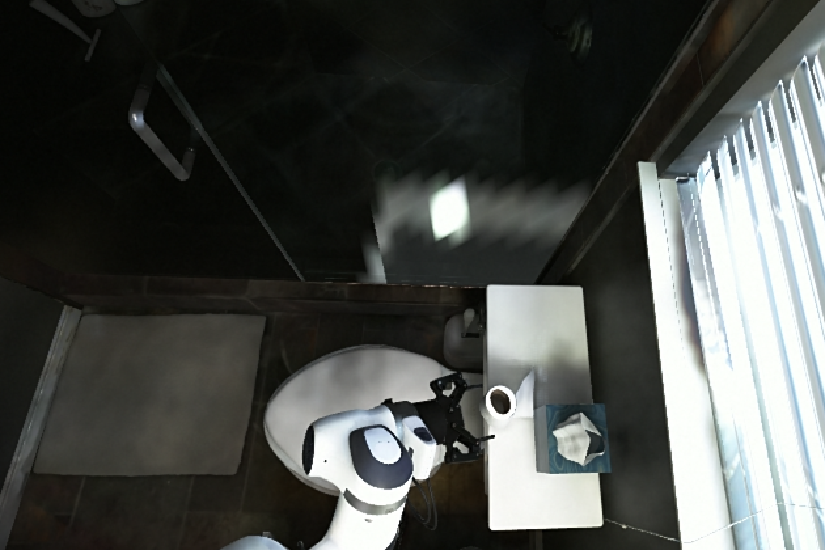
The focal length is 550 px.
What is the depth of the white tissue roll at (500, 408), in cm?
113.0
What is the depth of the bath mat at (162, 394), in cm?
164.4
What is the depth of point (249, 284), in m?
1.783
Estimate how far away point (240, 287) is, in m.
1.776
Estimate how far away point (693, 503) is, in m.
0.706
